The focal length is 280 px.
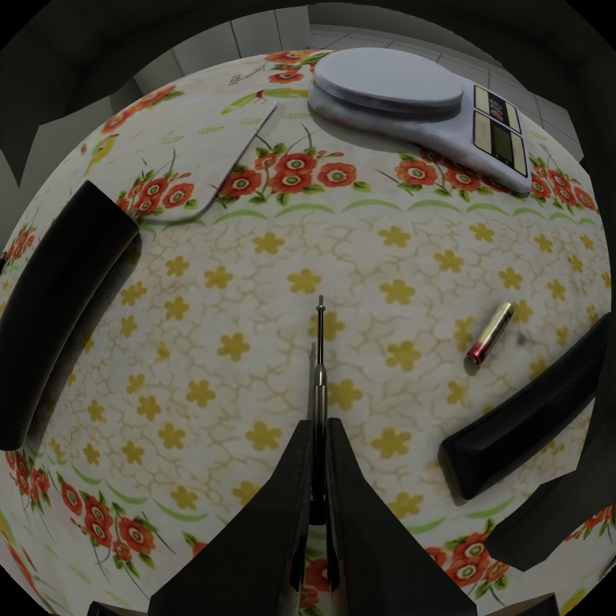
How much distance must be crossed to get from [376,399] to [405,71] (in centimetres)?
27.1

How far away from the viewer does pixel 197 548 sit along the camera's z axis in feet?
0.365

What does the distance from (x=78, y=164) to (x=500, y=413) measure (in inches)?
19.75

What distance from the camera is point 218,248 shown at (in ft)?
0.556

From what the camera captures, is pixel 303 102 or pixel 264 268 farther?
pixel 303 102

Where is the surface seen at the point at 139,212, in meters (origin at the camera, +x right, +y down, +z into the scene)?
(-0.140, -0.079, 0.191)

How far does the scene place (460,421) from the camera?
123mm

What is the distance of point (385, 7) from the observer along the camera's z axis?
8 mm

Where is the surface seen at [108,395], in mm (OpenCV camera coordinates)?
(-134, 59, 146)

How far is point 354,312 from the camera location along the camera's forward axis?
148mm

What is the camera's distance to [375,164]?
180 millimetres

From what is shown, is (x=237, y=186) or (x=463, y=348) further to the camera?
(x=237, y=186)

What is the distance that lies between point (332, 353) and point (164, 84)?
162.0cm

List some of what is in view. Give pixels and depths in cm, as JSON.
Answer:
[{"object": "long black bar", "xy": [505, 425], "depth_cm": 10.6}, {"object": "white kitchen scale", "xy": [375, 100], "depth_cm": 16.1}, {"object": "gold red battery", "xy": [476, 354], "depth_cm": 12.4}]

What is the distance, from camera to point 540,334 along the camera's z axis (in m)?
0.131

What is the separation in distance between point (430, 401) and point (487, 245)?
0.353 feet

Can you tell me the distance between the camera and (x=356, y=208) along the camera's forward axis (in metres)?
0.169

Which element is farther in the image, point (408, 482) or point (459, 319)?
point (459, 319)
